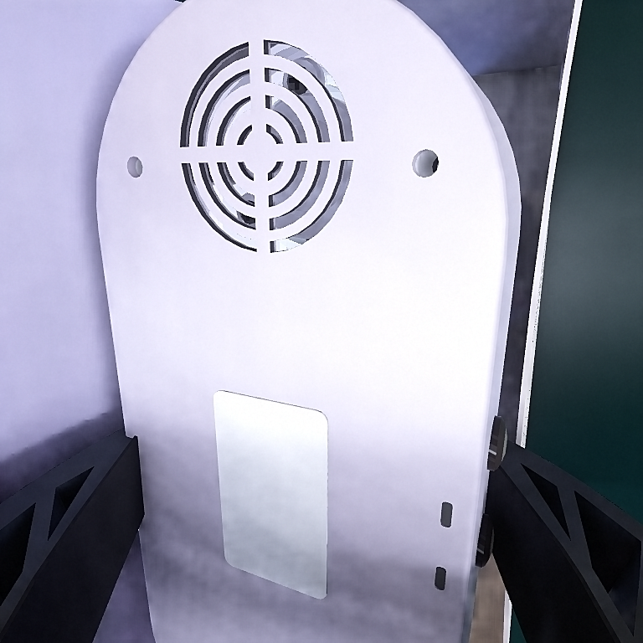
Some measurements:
Is the camera more than 0.04 m away from the surface at (x=297, y=356)?
Answer:
Yes
Based on this photo, what's the distance between the surface at (x=172, y=316) and the surface at (x=601, y=301) in m? No need to be exact. Just the number.
Answer:
0.17
Which has the larger distance to the camera, the surface at (x=601, y=301) or the surface at (x=321, y=125)?
Answer:
surface at (x=601, y=301)
I'm trying to tell which is farther from the camera, the surface at (x=172, y=316) or the surface at (x=527, y=130).
Answer:
surface at (x=527, y=130)
Which is nearest the camera out of the surface at (x=74, y=271) and the surface at (x=474, y=435)?
Answer:
surface at (x=474, y=435)
need distance the surface at (x=474, y=435) to the surface at (x=297, y=356)
(Unit: m) No need to be exact. Just the number.
Answer:
0.03
